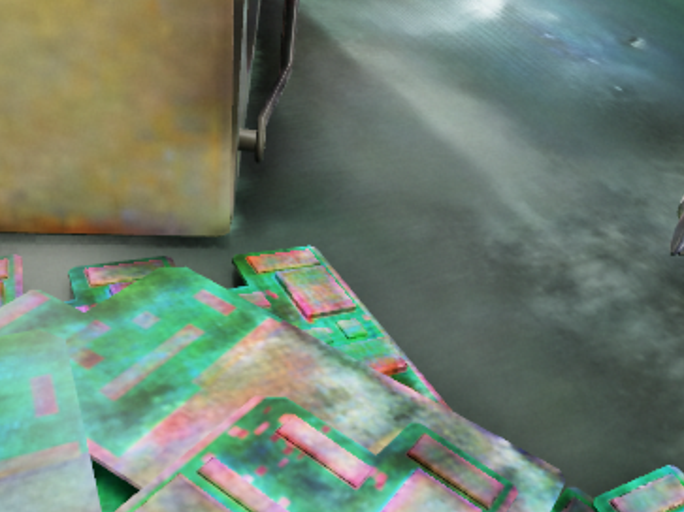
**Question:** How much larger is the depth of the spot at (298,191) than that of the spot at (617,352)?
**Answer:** Looks like 3.4 centimetres.

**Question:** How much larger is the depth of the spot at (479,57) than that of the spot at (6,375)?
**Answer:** Looks like 13.9 centimetres.

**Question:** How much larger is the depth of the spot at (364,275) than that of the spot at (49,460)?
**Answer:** Looks like 6.1 centimetres.

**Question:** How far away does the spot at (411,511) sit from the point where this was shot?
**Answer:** About 11.6 centimetres from the camera.

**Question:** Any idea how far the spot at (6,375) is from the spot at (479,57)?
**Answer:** The distance is about 18.4 centimetres.

